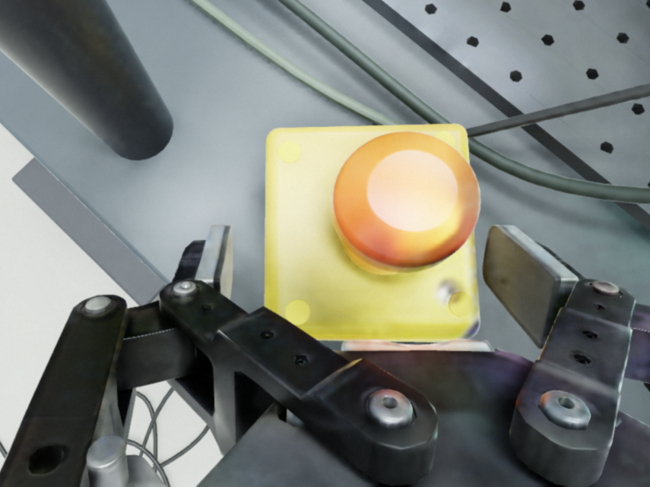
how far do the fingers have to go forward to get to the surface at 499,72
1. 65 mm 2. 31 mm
1. 65 mm
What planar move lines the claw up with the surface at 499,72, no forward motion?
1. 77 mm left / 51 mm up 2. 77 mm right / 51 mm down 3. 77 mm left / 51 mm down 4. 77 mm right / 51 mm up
4. 77 mm right / 51 mm up
